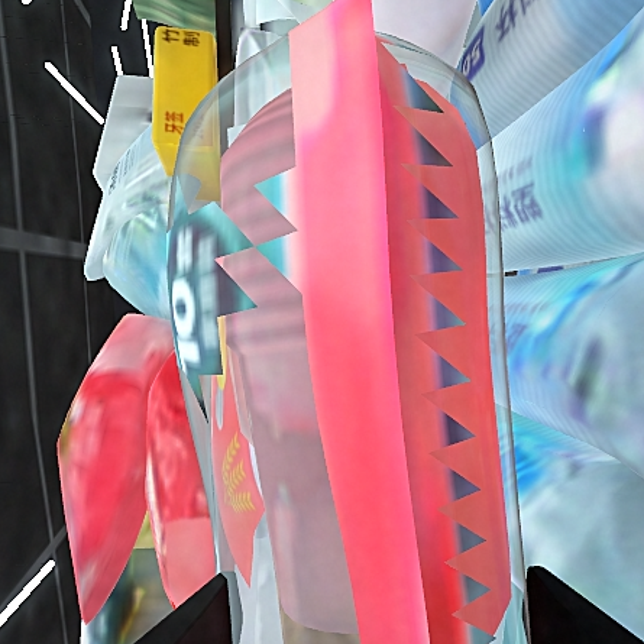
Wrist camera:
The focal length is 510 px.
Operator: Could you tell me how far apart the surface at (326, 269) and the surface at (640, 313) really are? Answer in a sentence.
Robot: It's about 11.5 cm.
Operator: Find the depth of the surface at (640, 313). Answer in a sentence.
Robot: I'd say 13.7 cm.
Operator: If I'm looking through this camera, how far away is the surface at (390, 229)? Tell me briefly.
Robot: Depth: 6.9 cm.
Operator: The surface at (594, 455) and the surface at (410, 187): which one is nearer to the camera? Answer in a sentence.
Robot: It looks like the surface at (410, 187) is nearer.
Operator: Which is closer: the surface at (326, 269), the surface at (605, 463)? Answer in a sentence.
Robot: Pretty sure it's the surface at (326, 269).
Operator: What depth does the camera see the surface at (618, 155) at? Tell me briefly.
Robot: Estimated at 15.5 cm.
